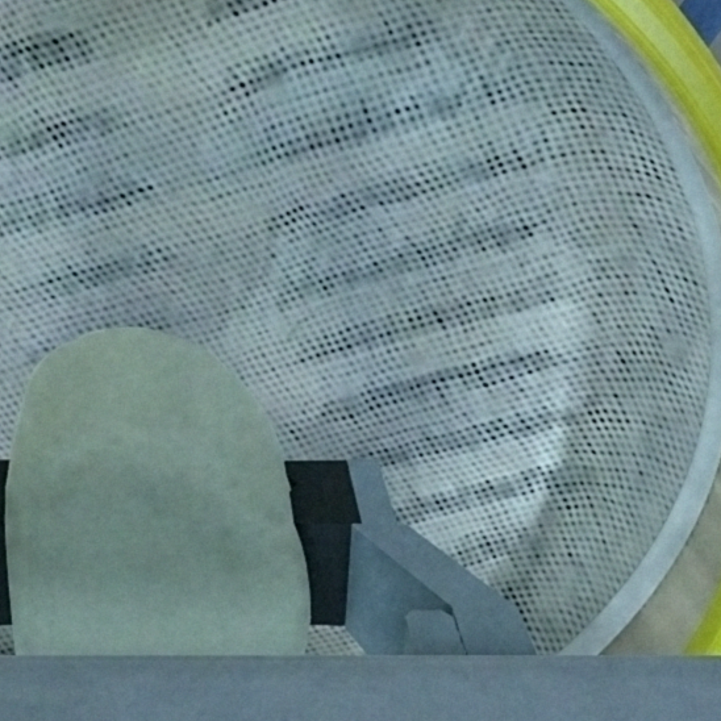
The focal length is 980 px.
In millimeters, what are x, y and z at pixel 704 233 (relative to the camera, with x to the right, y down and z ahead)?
(55, -22, 170)

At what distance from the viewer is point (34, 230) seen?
172mm

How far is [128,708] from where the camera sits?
0.10 metres

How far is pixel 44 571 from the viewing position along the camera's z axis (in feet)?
0.41

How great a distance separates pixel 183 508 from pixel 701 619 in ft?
0.36

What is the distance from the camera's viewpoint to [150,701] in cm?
9.9

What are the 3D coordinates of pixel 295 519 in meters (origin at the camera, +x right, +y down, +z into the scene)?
(-0.010, 0.021, 0.140)

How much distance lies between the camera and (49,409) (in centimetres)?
12.6

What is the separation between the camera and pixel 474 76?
0.17 metres

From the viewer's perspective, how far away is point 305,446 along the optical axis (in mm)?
204

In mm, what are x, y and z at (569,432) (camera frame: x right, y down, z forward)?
(40, 13, 211)

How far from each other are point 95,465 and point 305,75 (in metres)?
0.08

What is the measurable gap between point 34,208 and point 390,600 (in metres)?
0.09

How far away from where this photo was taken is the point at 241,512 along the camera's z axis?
0.13 metres

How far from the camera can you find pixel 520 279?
19.3cm
